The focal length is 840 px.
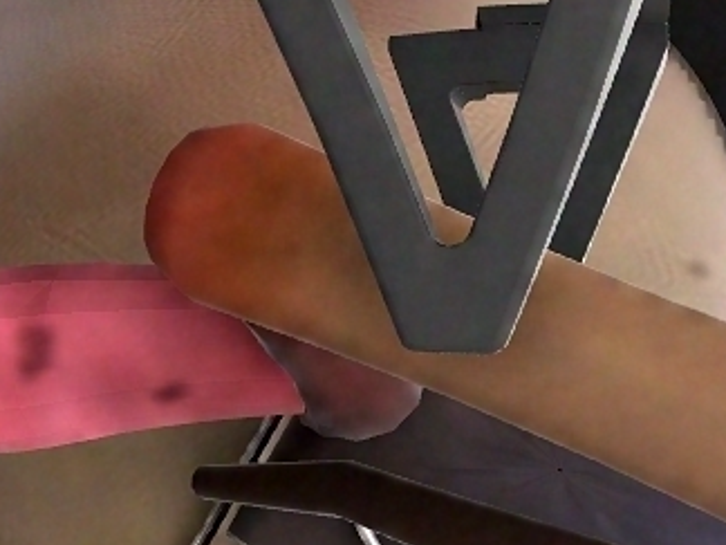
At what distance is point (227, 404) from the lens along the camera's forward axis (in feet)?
0.662

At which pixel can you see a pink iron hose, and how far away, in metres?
(7,382), 0.195 metres

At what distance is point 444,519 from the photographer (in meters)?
0.171

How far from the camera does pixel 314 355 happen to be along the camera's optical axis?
182 mm

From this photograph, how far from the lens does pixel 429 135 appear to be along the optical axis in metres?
0.197

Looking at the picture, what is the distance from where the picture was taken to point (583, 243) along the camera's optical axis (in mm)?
184

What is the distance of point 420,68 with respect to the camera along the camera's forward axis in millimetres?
200

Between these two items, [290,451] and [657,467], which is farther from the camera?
[290,451]

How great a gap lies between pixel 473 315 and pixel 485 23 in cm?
10.6

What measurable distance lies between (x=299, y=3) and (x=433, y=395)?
0.126 m

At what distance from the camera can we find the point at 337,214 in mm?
147

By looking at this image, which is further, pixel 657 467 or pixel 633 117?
pixel 633 117

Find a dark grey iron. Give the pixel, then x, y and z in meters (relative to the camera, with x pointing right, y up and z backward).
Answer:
(677, 516), at (0.078, -0.060, -0.191)

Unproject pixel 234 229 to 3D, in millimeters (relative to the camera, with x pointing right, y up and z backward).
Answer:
(-23, 8, -150)

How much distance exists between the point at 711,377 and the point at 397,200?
0.058 m

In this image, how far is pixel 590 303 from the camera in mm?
135

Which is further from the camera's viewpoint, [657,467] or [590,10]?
[657,467]

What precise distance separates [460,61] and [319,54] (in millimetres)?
91

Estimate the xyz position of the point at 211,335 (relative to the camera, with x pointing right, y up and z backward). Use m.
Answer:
(-0.036, -0.015, -0.196)
